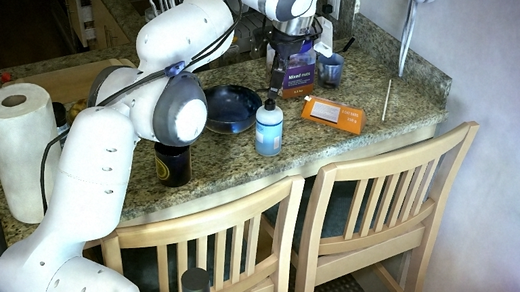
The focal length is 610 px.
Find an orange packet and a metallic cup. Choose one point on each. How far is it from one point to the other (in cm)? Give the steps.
Orange packet: pixel (326, 109), depth ≈ 166.5 cm
Metallic cup: pixel (328, 79), depth ≈ 177.9 cm
Difference in the image plane ≈ 9.6 cm
Depth difference = 177.9 - 166.5 = 11.4 cm
Distance = √(difference in the image plane² + depth difference²) = √(9.6² + 11.4²) = 14.9 cm
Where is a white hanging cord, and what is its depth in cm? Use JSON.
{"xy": [401, 59], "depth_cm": 181.2}
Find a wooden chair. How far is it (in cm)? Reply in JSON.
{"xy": [365, 225], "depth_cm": 162.6}
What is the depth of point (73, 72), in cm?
199.4
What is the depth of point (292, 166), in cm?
155.0
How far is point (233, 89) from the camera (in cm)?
169.4
